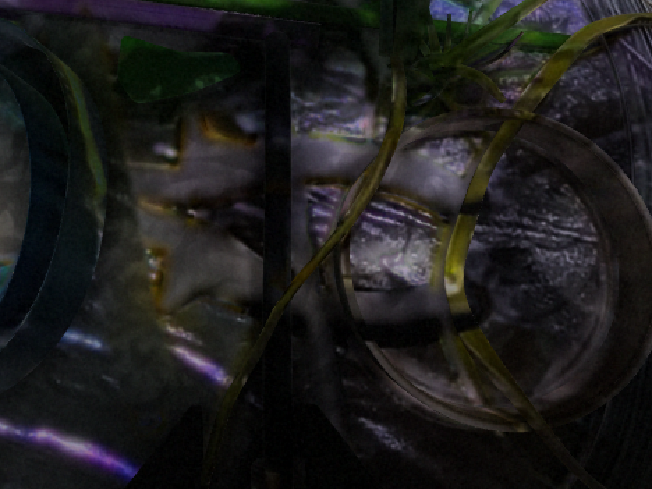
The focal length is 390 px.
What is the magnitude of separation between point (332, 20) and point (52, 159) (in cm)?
9.3

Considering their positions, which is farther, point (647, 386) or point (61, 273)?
point (647, 386)

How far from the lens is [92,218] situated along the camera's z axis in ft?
0.309

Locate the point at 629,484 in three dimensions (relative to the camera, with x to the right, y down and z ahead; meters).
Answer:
(0.073, 0.058, 0.120)

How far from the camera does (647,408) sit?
12.2 cm

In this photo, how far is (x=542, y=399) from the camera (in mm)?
120

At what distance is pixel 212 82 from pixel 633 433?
148mm

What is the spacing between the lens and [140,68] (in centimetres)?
10.3

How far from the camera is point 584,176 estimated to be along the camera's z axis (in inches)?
4.95

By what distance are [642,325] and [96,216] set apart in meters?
0.146

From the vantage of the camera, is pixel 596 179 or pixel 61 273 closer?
pixel 61 273

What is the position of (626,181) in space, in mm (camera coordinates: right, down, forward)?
(78, -19, 117)

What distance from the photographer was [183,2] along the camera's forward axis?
0.351 feet

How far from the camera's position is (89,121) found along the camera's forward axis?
0.094m

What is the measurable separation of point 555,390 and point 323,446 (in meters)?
0.073

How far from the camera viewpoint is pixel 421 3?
10.2cm

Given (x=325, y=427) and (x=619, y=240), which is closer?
(x=325, y=427)
